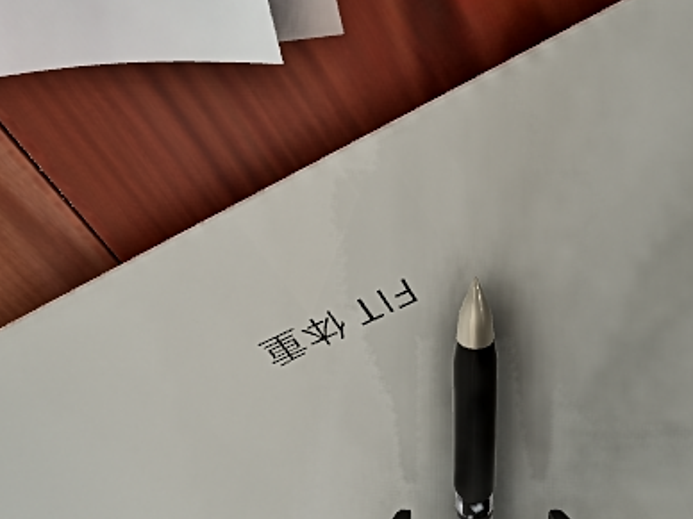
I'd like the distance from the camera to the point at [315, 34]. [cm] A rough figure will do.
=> ~11 centimetres
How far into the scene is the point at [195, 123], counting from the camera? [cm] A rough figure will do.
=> ~13 centimetres
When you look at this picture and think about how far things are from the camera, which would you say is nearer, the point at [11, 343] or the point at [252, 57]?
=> The point at [252, 57]
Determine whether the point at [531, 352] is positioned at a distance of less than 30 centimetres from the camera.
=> Yes
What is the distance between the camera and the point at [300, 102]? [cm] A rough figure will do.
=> ~12 centimetres
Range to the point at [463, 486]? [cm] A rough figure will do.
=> ~13 centimetres
